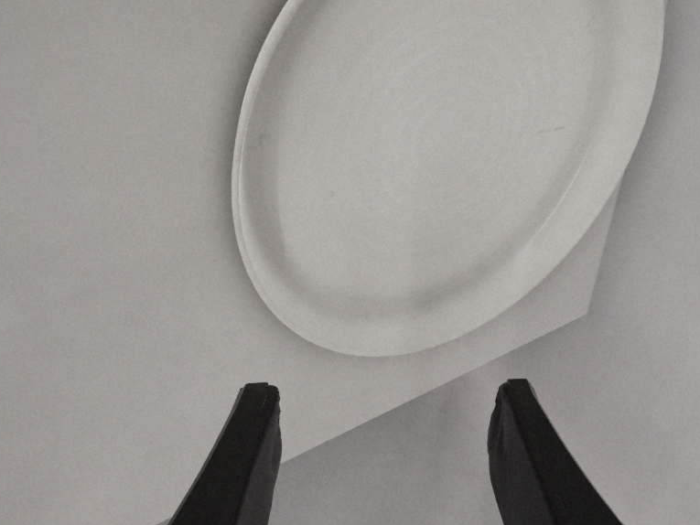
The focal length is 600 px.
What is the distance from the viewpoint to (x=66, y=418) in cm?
22.1

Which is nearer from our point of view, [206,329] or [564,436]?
[206,329]

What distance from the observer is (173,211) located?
0.197m

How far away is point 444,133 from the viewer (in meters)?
0.230

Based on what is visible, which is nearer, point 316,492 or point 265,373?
point 265,373

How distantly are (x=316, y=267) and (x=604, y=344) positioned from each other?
22.1 cm

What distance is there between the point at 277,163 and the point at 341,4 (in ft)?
0.177

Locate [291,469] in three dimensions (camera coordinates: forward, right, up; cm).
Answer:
(46.0, -4.5, -16.0)

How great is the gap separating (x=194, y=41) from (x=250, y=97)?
1.03 inches

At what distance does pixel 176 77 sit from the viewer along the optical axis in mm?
174

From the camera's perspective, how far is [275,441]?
110 mm

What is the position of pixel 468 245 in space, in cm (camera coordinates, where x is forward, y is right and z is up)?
(27.3, 5.4, 0.8)

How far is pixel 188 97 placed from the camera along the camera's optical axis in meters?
0.179

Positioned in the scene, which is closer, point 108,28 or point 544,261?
point 108,28

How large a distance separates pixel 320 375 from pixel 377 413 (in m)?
0.056

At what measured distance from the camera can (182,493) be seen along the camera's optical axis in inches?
10.85

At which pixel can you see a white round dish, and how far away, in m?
(445,131), 0.229 m

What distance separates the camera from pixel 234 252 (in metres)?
0.218
